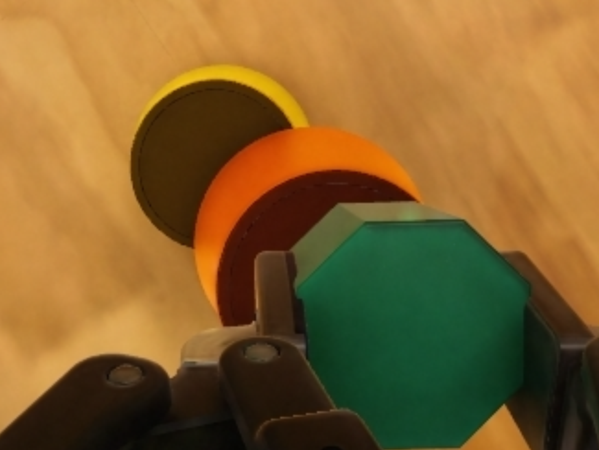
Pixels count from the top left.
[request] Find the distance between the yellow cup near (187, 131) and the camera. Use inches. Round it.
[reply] 12 inches
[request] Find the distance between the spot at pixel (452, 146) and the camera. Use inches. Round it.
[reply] 15 inches
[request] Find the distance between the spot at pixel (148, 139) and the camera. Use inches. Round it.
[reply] 12 inches
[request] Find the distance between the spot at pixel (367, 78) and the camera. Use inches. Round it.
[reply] 15 inches
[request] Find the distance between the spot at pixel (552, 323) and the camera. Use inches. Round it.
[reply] 5 inches
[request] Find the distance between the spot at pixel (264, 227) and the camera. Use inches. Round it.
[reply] 8 inches
